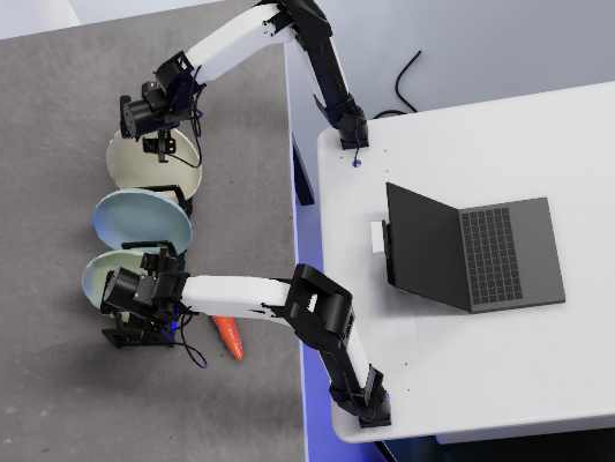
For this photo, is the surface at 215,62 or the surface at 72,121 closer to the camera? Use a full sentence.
Of the two, the surface at 215,62 and the surface at 72,121, the one nearest the camera is the surface at 215,62.
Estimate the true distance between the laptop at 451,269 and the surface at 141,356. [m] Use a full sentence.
The 3D distance between the laptop at 451,269 and the surface at 141,356 comes to 0.61 m.
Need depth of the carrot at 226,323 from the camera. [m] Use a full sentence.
Looking through the camera, the carrot at 226,323 is about 2.03 m away.
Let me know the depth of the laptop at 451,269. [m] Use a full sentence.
The camera sees the laptop at 451,269 at a depth of 1.98 m.
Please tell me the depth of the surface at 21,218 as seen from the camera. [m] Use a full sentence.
The camera is separated from the surface at 21,218 by 2.28 m.
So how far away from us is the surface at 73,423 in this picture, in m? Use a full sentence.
The surface at 73,423 has a depth from the camera of 2.02 m.
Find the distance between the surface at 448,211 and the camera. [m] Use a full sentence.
The distance between the lens and the surface at 448,211 is 2.05 m.
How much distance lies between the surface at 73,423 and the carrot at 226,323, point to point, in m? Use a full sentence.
The vector from the surface at 73,423 to the carrot at 226,323 has a length of 0.34 m.
